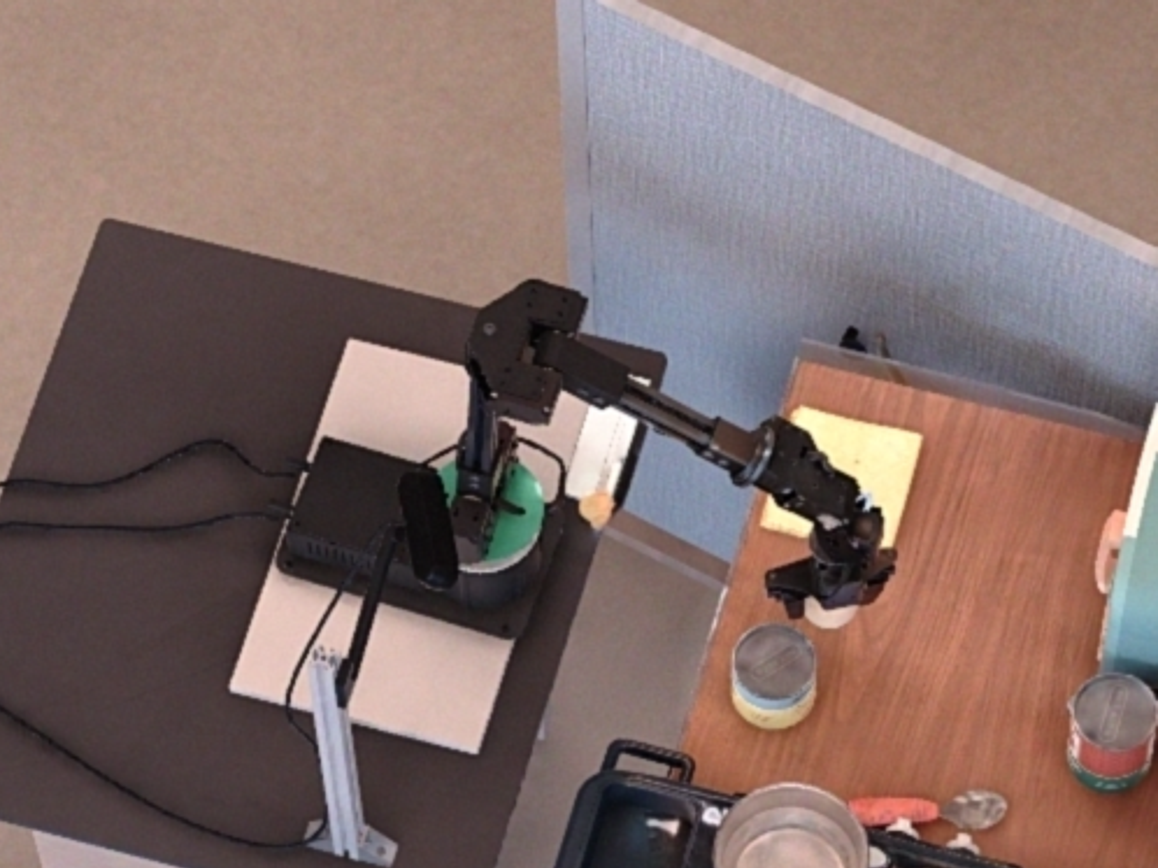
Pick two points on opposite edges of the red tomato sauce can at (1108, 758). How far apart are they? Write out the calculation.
Actual size ≈ 6.5 cm
Edge pixels: (1067, 753), (1151, 765)
Size in pixels = √((1151 - 1067)² + (765 - 753)²) = 85 px
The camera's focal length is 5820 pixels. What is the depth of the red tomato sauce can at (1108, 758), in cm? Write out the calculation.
Depth = focal length × actual size / size in pixels = 5820 × 6.5 / 85 = 445.1 cm
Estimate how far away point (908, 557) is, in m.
4.582
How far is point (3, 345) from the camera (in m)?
5.520
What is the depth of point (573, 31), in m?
4.650
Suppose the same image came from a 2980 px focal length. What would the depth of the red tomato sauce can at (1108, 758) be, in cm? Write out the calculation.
Depth = focal length × actual size / size in pixels = 2980 × 6.5 / 85 = 227.9 cm
